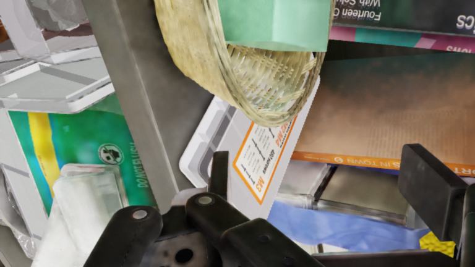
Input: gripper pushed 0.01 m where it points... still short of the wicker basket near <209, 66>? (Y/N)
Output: Y
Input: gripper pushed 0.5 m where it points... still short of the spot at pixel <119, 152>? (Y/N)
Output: N
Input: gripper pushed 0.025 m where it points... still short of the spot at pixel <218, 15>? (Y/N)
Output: N
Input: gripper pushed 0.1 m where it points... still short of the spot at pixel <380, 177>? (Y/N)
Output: Y
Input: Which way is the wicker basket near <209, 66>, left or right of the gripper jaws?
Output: left
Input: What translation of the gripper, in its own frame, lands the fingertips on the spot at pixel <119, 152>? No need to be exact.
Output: left: 14 cm; down: 8 cm; forward: 19 cm
